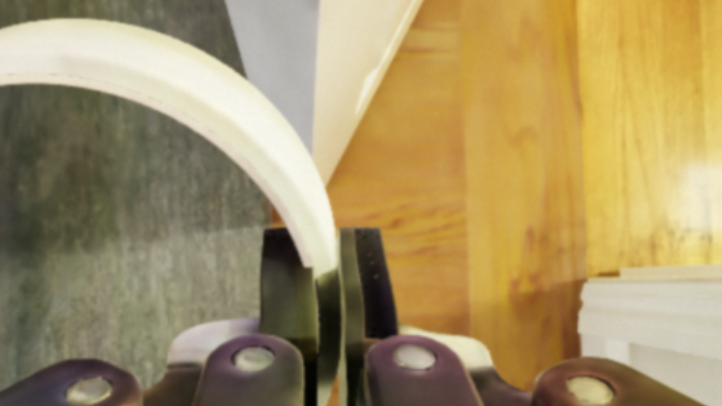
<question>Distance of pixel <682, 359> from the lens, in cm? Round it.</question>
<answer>84 centimetres</answer>
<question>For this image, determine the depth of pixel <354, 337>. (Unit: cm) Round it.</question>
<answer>11 centimetres</answer>
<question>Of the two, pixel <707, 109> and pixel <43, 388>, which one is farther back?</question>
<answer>pixel <707, 109></answer>
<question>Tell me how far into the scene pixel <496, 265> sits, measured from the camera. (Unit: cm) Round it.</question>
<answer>111 centimetres</answer>
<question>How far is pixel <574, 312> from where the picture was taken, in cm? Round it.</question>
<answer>111 centimetres</answer>
